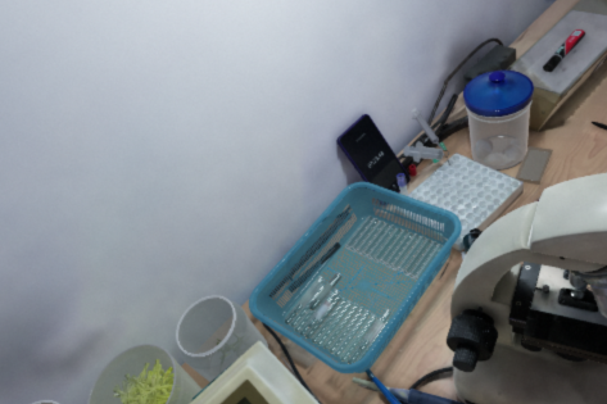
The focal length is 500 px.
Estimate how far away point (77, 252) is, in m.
0.612
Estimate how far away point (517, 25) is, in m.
1.152
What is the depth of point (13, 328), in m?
0.593
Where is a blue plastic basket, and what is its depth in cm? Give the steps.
Location: (263, 302)
Edge pixels: (306, 232), (414, 307)
Apparent size = √((414 − 306)² + (307 − 232)²) = 131 px
Actual size ≈ 22.1 cm
Distance from the camera = focal length × actual size ÷ apparent size = 500 × 22.1 ÷ 131 = 84.4 cm
